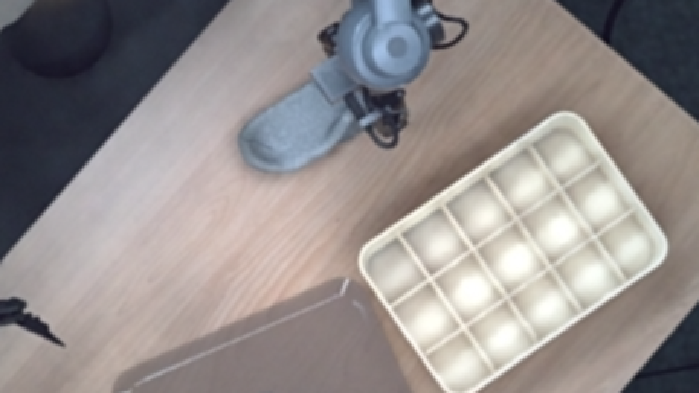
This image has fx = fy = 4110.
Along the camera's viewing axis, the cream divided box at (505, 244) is 4.43 metres out.
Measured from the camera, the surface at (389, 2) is 4.10 metres away.
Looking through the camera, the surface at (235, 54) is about 4.45 metres away.
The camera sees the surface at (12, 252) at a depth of 4.43 metres.
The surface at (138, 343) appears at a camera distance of 4.42 metres.
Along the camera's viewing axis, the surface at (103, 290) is 4.42 metres out.
